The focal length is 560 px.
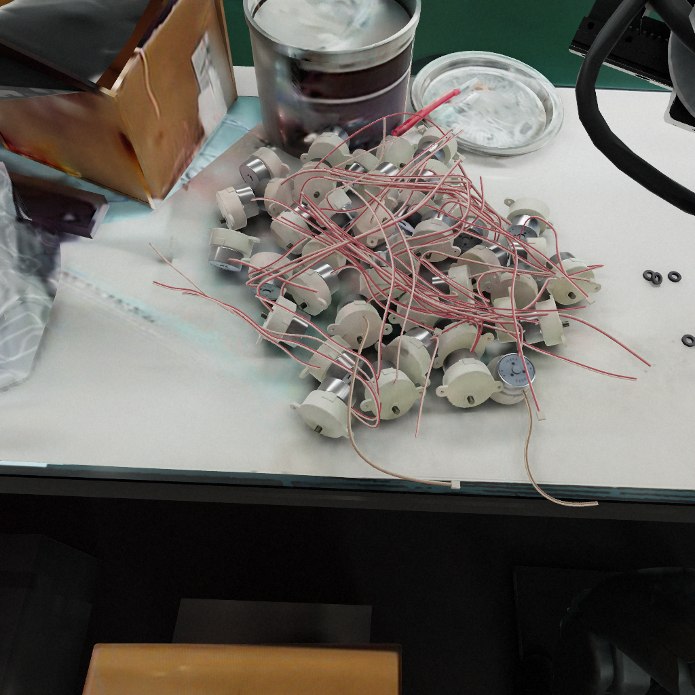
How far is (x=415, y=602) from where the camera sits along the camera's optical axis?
0.975 meters

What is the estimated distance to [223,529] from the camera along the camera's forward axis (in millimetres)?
1030

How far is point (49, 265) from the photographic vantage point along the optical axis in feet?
1.312

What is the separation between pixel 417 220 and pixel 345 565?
2.502 ft

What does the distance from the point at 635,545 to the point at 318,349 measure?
37.30 inches

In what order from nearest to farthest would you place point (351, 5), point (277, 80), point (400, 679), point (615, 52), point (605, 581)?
1. point (615, 52)
2. point (277, 80)
3. point (351, 5)
4. point (400, 679)
5. point (605, 581)

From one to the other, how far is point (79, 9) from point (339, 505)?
15.54 inches

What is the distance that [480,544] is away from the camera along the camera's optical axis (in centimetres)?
102.5

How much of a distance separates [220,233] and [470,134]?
0.245 metres

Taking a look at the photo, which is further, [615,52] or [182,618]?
[182,618]

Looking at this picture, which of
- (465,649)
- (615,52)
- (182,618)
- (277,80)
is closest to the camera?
(615,52)

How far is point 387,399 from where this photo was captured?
343mm

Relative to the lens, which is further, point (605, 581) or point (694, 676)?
point (605, 581)

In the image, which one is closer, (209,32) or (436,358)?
(436,358)

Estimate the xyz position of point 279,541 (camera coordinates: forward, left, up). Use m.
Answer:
(1.021, 0.125, -0.355)

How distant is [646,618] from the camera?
0.482 meters

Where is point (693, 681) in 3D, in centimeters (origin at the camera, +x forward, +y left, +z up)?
(42.6, -26.4, -25.5)

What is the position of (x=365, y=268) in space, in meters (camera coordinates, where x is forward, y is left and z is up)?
(0.377, -0.012, 0.053)

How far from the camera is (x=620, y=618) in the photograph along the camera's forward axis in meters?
0.539

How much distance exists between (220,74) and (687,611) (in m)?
0.568

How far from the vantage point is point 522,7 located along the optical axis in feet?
1.981

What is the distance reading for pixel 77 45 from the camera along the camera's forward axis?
385 mm

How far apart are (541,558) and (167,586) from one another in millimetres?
670
